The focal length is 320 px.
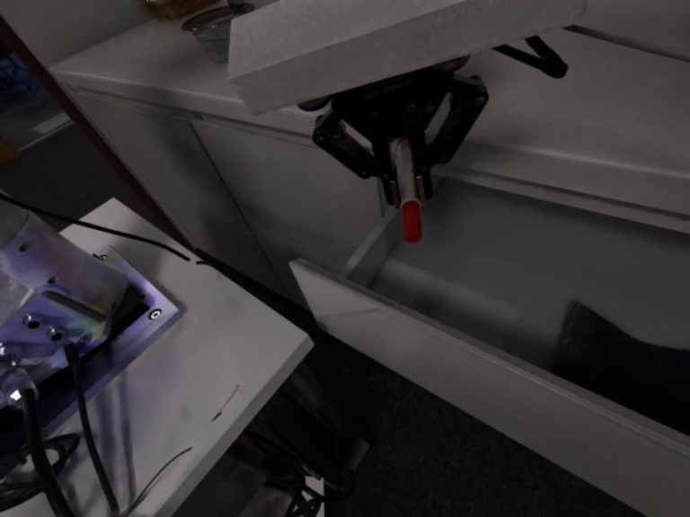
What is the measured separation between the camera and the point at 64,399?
0.377m

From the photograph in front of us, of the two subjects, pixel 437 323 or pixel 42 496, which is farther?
pixel 42 496

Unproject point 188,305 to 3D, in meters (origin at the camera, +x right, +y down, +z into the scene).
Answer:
(-0.223, 0.067, 0.454)

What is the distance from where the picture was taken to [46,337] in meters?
0.381

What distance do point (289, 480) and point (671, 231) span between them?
0.651 metres

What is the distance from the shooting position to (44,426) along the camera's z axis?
36.0cm

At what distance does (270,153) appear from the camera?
1.897ft

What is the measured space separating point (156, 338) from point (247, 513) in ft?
1.263

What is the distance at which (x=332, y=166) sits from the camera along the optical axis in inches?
19.87

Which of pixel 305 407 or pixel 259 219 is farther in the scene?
pixel 305 407

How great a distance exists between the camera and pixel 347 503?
0.886m

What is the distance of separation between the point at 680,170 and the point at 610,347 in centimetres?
19.7

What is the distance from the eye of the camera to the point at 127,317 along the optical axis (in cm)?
42.5

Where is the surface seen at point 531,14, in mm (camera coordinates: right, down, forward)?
(63, -83, 109)

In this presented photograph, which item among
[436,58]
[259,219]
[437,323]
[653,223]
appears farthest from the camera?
[259,219]

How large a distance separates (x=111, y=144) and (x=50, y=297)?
3.081 ft

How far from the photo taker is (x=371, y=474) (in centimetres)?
91.9

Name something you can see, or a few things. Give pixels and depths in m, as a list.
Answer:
- base cabinet door (193, 182): 0.889 m
